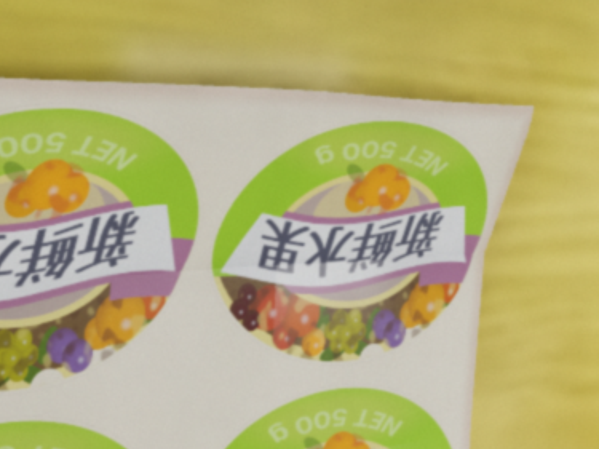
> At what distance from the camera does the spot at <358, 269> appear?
28.5 centimetres
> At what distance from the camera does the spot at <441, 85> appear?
30.2 centimetres
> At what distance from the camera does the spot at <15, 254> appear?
23.4 centimetres
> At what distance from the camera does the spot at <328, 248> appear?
27.8 centimetres
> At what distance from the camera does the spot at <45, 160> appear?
22.9 centimetres
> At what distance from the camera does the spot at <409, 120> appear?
27.5 centimetres
